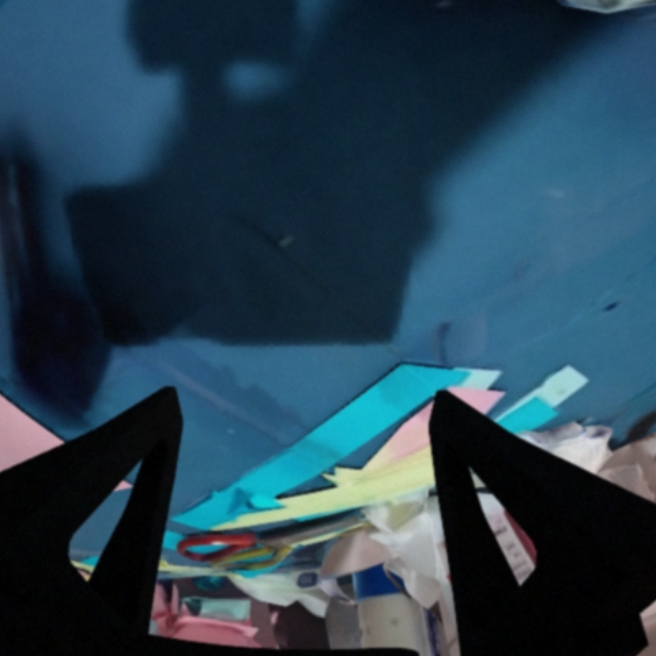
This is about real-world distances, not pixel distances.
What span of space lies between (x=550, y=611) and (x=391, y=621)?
1.298 ft

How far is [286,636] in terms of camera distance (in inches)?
17.30

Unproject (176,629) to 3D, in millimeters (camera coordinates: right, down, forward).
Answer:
(-181, 370, 407)

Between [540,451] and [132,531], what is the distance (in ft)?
0.300

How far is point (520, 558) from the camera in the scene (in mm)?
230

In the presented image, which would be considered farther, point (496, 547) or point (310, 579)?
point (310, 579)

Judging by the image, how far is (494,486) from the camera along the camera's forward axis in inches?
2.92

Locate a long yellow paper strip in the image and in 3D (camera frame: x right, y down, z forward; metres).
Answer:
[404,475], at (0.051, 0.098, 0.268)

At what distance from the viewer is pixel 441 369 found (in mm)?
199

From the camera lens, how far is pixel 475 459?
0.084 metres

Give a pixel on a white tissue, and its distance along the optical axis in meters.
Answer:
[414,538], 0.279 meters

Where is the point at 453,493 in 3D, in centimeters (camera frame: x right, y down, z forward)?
(3.1, 4.1, 9.7)

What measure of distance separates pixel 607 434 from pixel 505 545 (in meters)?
0.108

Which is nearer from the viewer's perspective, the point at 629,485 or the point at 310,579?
the point at 629,485

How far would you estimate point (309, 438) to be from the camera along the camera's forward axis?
0.761 ft

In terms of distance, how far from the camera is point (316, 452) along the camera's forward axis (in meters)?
0.243

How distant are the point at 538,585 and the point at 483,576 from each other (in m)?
0.034

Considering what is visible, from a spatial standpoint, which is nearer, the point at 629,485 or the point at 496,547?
the point at 496,547

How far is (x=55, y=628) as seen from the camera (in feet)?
0.101
